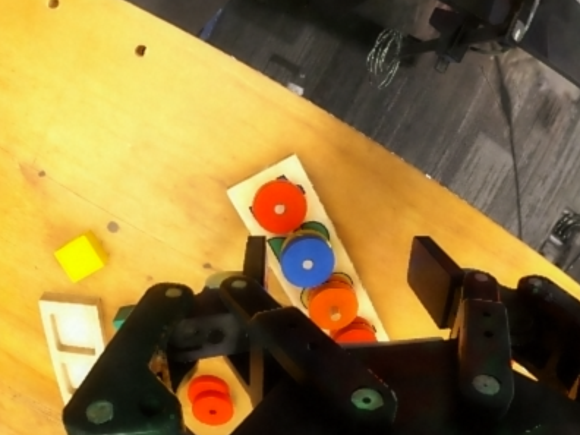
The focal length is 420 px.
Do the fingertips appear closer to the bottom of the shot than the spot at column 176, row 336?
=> no
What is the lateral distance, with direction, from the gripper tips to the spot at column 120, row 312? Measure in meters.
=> left 0.142 m
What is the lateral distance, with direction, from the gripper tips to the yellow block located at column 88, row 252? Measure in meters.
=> left 0.159 m
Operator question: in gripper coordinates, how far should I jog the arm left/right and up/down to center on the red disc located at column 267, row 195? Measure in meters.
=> left 0.027 m, then down 0.013 m
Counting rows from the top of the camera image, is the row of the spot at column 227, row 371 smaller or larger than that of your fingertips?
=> larger
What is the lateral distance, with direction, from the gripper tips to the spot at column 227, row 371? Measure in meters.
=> left 0.062 m
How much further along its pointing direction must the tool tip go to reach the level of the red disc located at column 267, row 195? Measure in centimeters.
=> 11.1 cm
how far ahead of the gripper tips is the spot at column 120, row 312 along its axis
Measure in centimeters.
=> 11.4 cm
